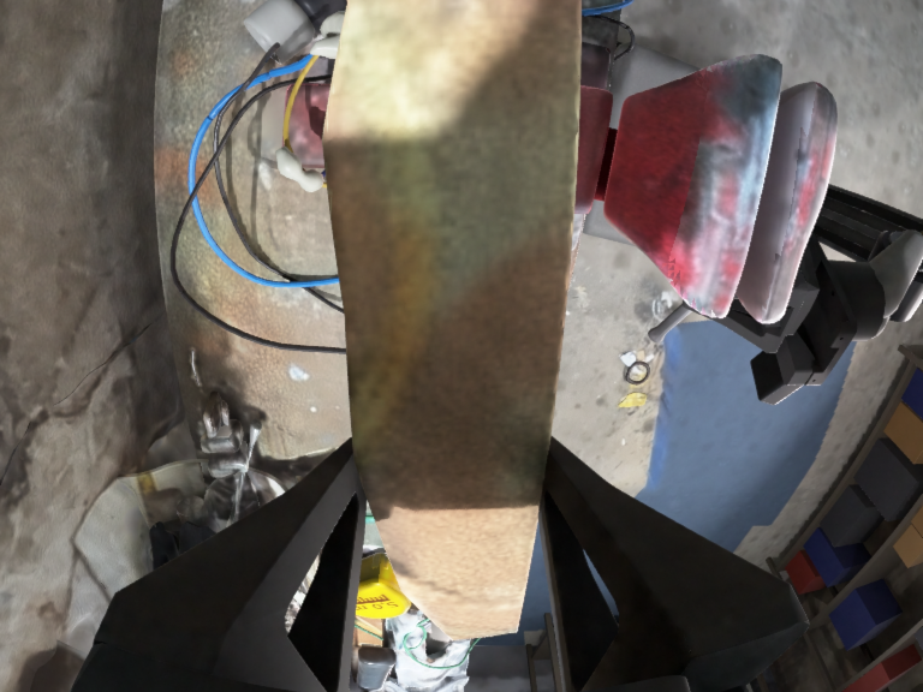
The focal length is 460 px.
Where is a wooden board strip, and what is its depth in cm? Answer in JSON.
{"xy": [460, 496], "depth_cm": 10.6}
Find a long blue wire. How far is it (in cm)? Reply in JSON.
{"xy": [206, 232], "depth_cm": 21.7}
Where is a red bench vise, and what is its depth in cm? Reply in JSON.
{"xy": [662, 166], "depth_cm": 15.0}
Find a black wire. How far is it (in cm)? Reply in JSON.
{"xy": [184, 293], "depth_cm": 16.9}
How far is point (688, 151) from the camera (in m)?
0.142
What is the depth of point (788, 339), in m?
0.255
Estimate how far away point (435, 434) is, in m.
0.096
